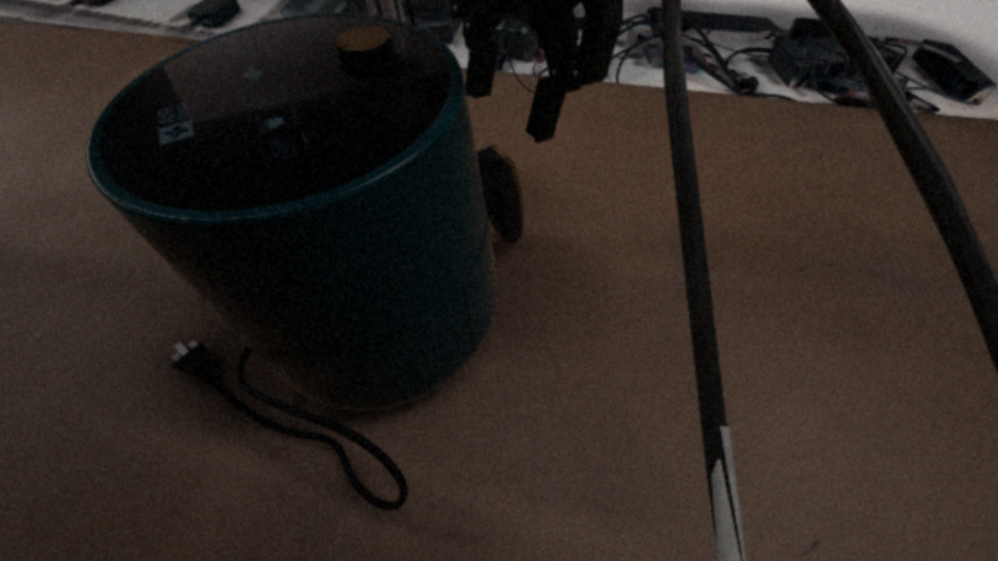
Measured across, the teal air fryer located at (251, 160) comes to 21 cm.
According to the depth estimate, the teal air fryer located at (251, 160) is 22 cm from the camera.
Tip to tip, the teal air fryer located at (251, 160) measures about 30 cm.
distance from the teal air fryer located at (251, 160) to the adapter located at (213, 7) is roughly 91 cm
